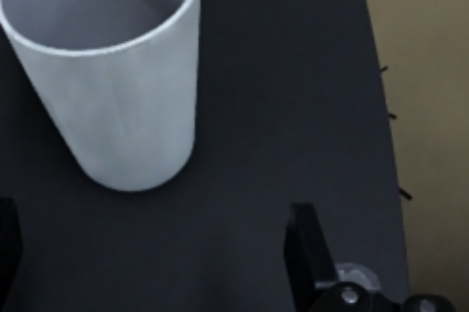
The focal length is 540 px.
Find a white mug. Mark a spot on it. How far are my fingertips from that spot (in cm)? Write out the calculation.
Where the fingertips would meet: at (152, 200), depth ≈ 17.7 cm
White mug: at (78, 8), depth ≈ 26.8 cm
Forward = object depth − fingertip depth = 26.8 − 17.7 = 9.1 cm
Right of the fingertips ≈ -4.1 cm
Down from the fingertips ≈ -7.6 cm
Distance = √(forward² + right² + down²) = √(9.1² + (-4.1)² + (-7.6)²) = 12.5 cm
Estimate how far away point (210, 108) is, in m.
0.32
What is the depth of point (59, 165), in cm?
30.2
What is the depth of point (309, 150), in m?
0.30
